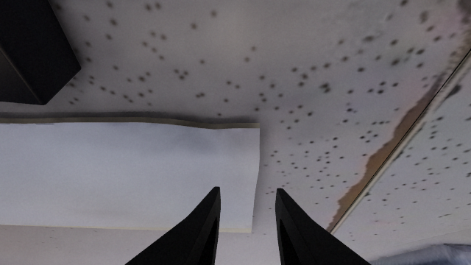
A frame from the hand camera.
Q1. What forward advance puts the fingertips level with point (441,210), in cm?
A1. 6 cm

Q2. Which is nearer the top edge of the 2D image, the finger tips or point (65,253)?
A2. The finger tips

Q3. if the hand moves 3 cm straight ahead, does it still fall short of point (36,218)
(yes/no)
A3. Yes

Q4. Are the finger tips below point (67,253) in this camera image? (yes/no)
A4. No

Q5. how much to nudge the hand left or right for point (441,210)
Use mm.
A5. 169 mm right

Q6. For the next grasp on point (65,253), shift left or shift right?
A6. Left

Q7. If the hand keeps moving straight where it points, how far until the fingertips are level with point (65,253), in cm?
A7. 13 cm

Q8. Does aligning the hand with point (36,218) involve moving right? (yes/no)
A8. No

